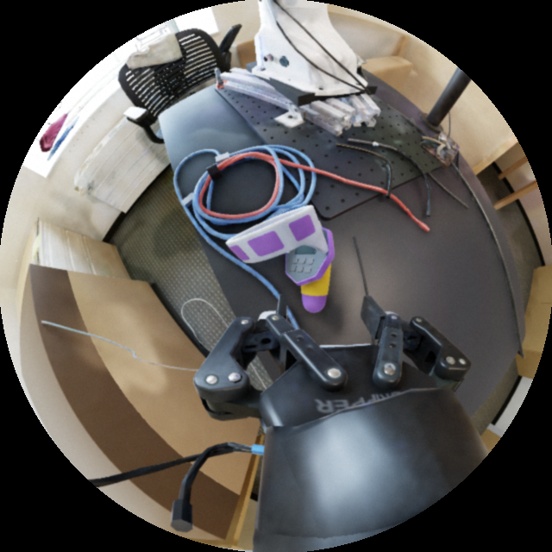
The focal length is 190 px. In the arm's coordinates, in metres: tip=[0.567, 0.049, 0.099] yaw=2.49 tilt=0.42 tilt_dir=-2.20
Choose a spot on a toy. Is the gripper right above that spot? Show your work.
Toy: pixel (314, 255)
Where the gripper would land: (319, 301)
Offset right in the picture ~ -0.009 m
Offset up in the picture ~ 0.046 m
Picture right, in the arm's axes = (cos(yaw), sin(yaw)) = (cos(2.49), sin(2.49)) = (-0.795, 0.606)
Picture up, in the arm's axes = (-sin(yaw), cos(yaw)) = (-0.606, -0.795)
Move = offset right * picture right + offset up * picture up = -0.009 * (-0.795, 0.606) + 0.046 * (-0.606, -0.795) = (-0.021, -0.042) m
Goal = tip + move = (0.567, 0.049) + (-0.021, -0.042) = (0.546, 0.007) m
Distance to move = sqrt((-0.021)**2 + (-0.042)**2) = 0.047 m
Lined up (within 0.02 m)? 0.047 >= 0.02, so no
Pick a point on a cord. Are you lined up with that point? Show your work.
Cord: pixel (427, 181)
Where the gripper would land: (319, 301)
Offset right in the picture ~ 0.186 m
Offset up in the picture ~ 0.182 m
Picture right, in the arm's axes = (cos(yaw), sin(yaw)) = (cos(2.49), sin(2.49)) = (-0.795, 0.606)
Picture up, in the arm's axes = (-sin(yaw), cos(yaw)) = (-0.606, -0.795)
Move = offset right * picture right + offset up * picture up = 0.186 * (-0.795, 0.606) + 0.182 * (-0.606, -0.795) = (-0.258, -0.032) m
Goal = tip + move = (0.567, 0.049) + (-0.258, -0.032) = (0.309, 0.017) m
Distance to move = sqrt((-0.258)**2 + (-0.032)**2) = 0.260 m
Lined up (within 0.02 m)? 0.260 >= 0.02, so no
